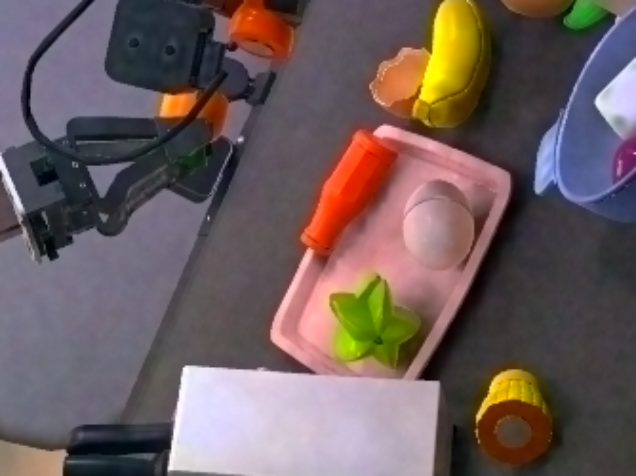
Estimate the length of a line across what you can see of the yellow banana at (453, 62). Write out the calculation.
Physical size: about 3.5 cm
Opposite edges: (430, 57), (489, 71)
Size in pixels = sqrt((489 - 430)^2 + (71 - 57)^2) = 61 px
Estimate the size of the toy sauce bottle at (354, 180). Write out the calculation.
Physical size: about 7.8 cm
Opposite edges: (311, 249), (381, 139)
Size in pixels = sqrt((381 - 311)^2 + (249 - 139)^2) = 130 px
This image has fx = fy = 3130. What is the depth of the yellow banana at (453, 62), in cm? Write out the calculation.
Distance = focal length * physical size / size in pixels = 3130 * 3.5 / 61 = 179.6 cm
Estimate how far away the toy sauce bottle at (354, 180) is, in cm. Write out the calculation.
Distance = focal length * physical size / size in pixels = 3130 * 7.8 / 130 = 187.8 cm
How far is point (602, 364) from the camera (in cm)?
154.6
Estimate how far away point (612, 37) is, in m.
1.585
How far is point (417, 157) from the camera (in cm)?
184.5
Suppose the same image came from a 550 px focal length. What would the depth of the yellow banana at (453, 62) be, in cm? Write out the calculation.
Distance = focal length * physical size / size in pixels = 550 * 3.5 / 61 = 31.6 cm
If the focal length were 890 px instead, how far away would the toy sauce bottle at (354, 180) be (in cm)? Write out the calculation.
Distance = focal length * physical size / size in pixels = 890 * 7.8 / 130 = 53.4 cm
